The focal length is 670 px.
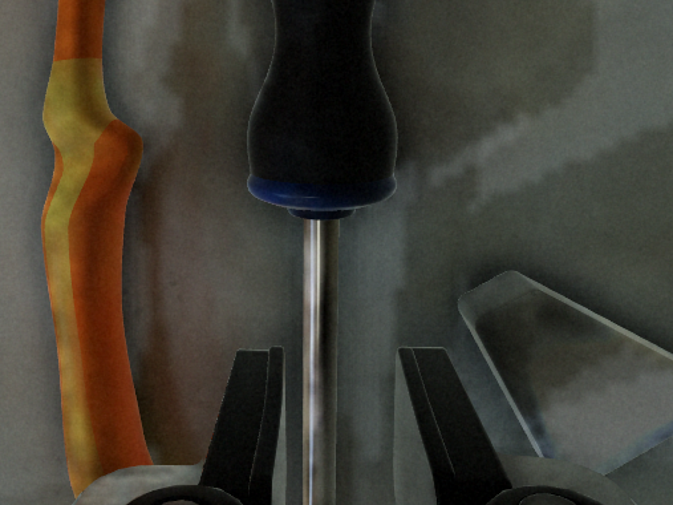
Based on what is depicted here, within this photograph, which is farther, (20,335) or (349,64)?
(20,335)

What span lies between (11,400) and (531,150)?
10.0 cm

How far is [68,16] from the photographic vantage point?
0.293 ft

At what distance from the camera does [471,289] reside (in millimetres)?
118

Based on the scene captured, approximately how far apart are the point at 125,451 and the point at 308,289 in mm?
39

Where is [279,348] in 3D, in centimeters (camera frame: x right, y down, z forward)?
(-0.8, 1.3, 9.2)

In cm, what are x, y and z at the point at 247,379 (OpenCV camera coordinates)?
(-1.1, 1.6, 8.5)

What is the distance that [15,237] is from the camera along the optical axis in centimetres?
11.2

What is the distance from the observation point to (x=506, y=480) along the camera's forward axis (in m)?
0.063

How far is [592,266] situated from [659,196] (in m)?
0.016

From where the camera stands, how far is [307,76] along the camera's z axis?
0.288 ft

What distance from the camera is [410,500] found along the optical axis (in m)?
0.081

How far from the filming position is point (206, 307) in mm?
116

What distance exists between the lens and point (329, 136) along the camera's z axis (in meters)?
0.087

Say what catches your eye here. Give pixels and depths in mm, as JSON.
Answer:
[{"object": "clear wedge-shaped block", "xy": [620, 380], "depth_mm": 106}]

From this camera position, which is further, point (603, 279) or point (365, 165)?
point (603, 279)

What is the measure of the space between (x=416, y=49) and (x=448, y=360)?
5.1 centimetres
